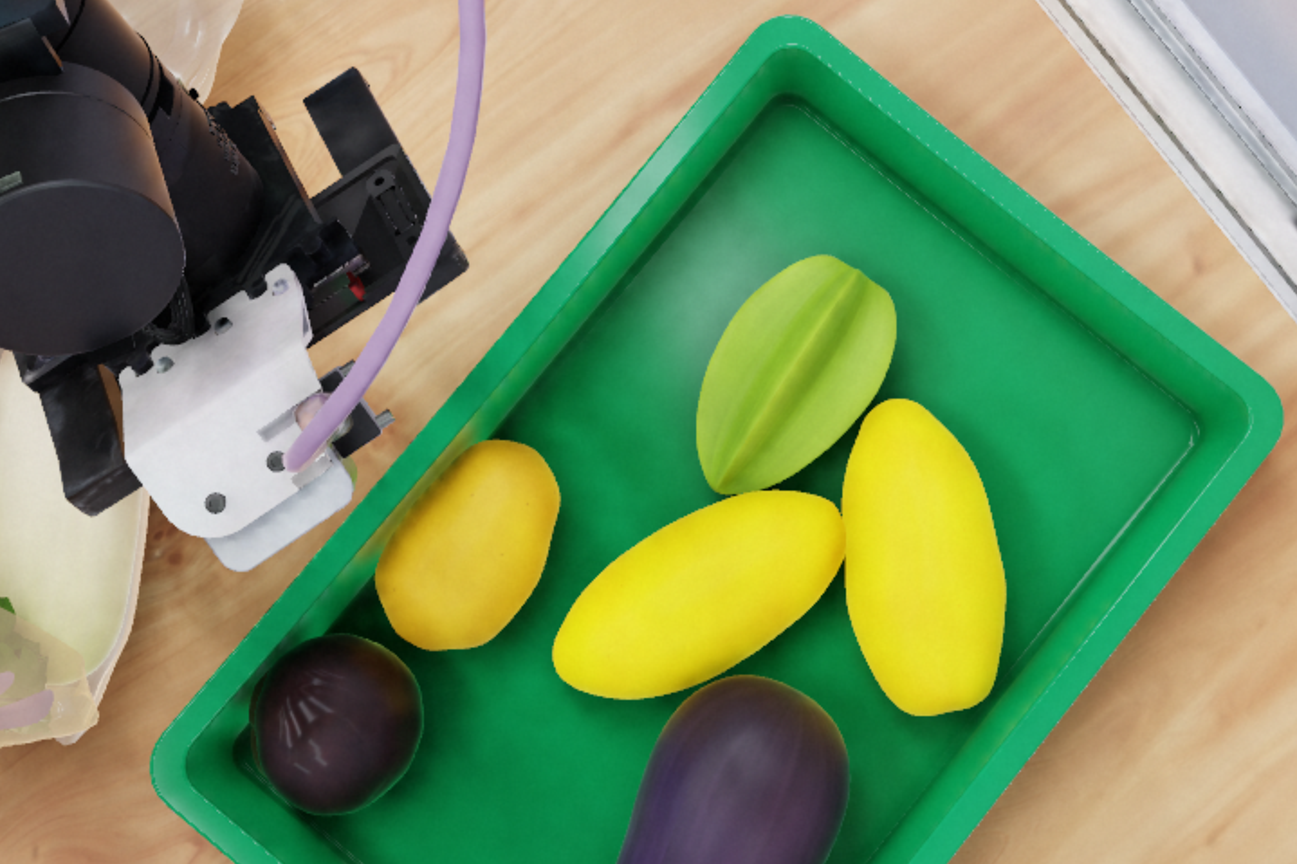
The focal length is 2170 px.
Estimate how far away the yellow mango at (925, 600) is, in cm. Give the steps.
Actual size ≈ 11.6 cm
Edge pixels: (917, 402), (931, 715)
Apparent size = √((931 - 917)² + (715 - 402)²) = 313 px
Distance = focal length · actual size / apparent size = 2170 · 11.6 / 313 = 80.4 cm
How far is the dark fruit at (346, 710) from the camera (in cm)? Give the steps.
Actual size ≈ 6.3 cm
Edge pixels: (272, 785), (399, 658)
Apparent size = √((399 - 272)² + (785 - 658)²) = 180 px
Distance = focal length · actual size / apparent size = 2170 · 6.3 / 180 = 76.0 cm
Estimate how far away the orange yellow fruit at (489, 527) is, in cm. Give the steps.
Actual size ≈ 8.3 cm
Edge pixels: (402, 636), (543, 460)
Apparent size = √((543 - 402)² + (636 - 460)²) = 226 px
Distance = focal length · actual size / apparent size = 2170 · 8.3 / 226 = 79.7 cm
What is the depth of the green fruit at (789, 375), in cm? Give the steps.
Actual size ≈ 9.8 cm
Edge pixels: (709, 483), (864, 276)
Apparent size = √((864 - 709)² + (483 - 276)²) = 259 px
Distance = focal length · actual size / apparent size = 2170 · 9.8 / 259 = 82.1 cm
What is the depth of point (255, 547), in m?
0.59
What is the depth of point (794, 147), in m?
0.87
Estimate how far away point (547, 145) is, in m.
0.87
